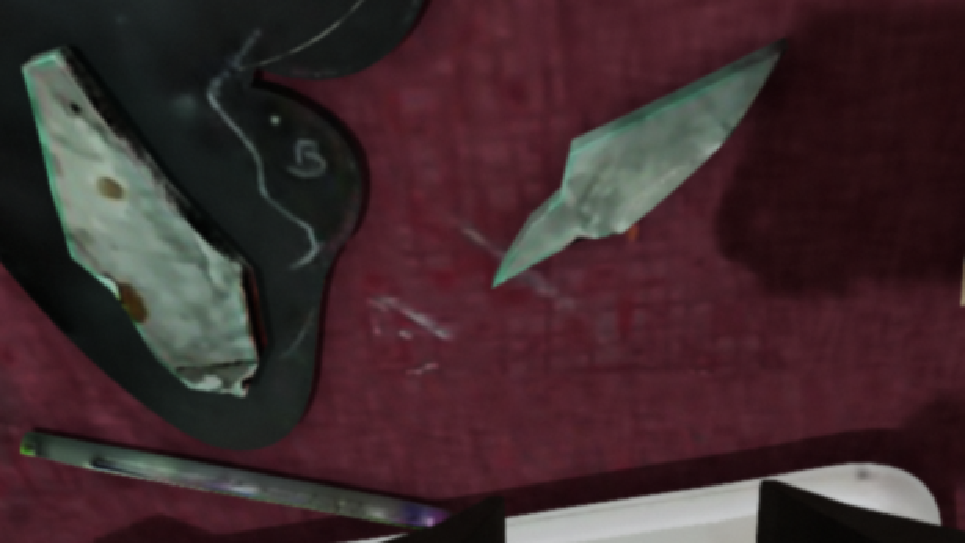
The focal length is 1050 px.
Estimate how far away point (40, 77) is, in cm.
25.0
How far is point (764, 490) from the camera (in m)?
0.180
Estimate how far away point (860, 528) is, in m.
0.131
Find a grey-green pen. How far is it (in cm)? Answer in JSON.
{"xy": [151, 471], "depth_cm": 33.0}
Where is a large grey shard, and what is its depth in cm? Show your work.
Location: (118, 215)
Edge pixels: (31, 106), (254, 373)
Size in the image = sqrt((254 - 31)^2 + (373 - 106)^2) = 348 px
True size: about 9.0 cm
Distance = focal length * true size / size in the image = 1050 * 9.0 / 348 = 27.2 cm
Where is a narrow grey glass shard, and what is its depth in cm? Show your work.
Location: (606, 159)
Edge pixels: (617, 119), (658, 203)
Size in the image = sqrt((658 - 617)^2 + (203 - 119)^2) = 93 px
True size: about 2.4 cm
Distance = focal length * true size / size in the image = 1050 * 2.4 / 93 = 27.1 cm
